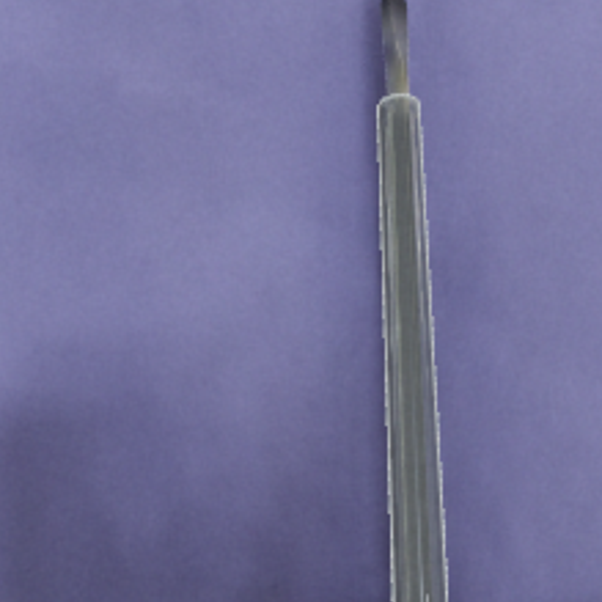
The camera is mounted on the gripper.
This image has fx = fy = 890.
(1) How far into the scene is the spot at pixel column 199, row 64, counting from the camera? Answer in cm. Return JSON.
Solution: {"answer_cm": 10.1}
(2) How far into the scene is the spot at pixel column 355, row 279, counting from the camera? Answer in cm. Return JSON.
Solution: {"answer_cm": 9.7}
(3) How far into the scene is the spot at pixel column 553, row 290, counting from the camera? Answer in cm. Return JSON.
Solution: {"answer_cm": 9.8}
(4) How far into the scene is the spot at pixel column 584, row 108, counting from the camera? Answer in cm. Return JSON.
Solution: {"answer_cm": 10.2}
